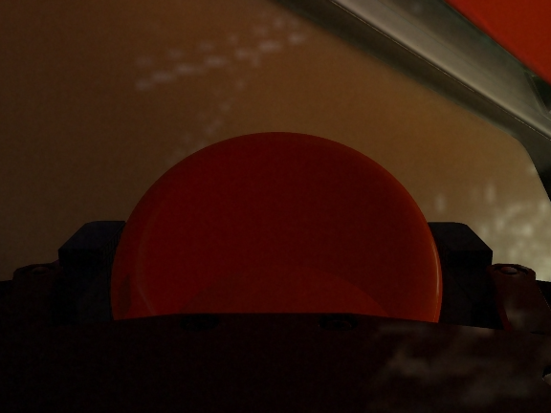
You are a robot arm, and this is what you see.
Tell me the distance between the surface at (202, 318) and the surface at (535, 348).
The distance is about 3.8 cm.

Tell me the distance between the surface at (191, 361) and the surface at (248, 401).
The distance is about 1.0 cm.

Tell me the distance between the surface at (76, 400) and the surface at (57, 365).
The distance is about 0.8 cm.

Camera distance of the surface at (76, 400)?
Maybe 6.1 cm.

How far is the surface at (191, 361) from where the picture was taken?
Roughly 6.8 cm.

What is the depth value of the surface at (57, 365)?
The depth is 6.7 cm.

